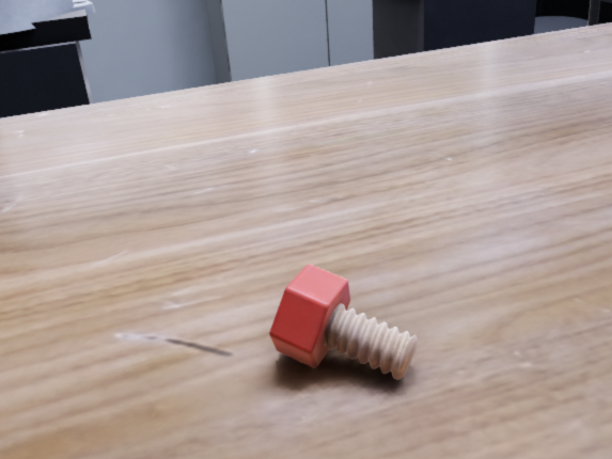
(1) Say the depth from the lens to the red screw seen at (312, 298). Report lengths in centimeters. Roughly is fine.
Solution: 16 cm.
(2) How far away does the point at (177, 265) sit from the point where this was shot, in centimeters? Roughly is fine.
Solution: 22 cm.
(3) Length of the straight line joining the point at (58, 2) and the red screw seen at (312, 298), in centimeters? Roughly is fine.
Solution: 57 cm.
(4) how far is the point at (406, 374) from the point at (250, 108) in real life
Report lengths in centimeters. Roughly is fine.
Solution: 24 cm.
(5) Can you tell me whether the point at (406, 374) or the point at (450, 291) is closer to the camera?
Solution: The point at (406, 374).
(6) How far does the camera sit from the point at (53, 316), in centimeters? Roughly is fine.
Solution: 20 cm.
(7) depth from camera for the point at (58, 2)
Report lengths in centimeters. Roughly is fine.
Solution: 62 cm.
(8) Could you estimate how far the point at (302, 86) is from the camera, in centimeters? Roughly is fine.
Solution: 41 cm.
